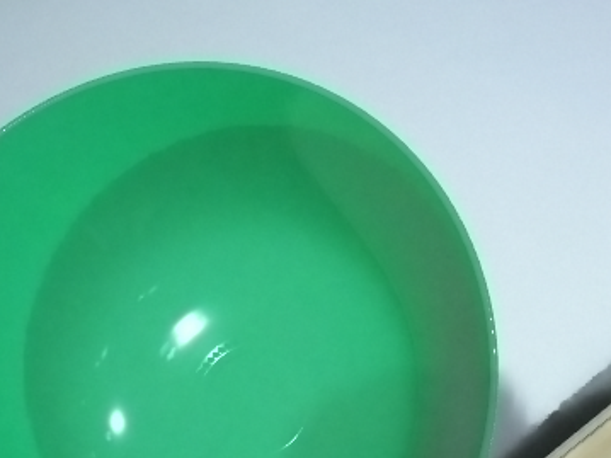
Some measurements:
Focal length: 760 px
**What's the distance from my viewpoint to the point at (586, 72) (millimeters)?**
approximately 267 mm

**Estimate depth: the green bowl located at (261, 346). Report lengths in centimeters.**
approximately 25.4 cm

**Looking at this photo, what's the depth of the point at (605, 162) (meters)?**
approximately 0.255 m

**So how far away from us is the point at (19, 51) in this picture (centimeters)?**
approximately 31.6 cm

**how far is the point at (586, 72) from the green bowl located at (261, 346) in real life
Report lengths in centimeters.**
approximately 14.7 cm

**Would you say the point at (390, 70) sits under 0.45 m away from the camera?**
yes

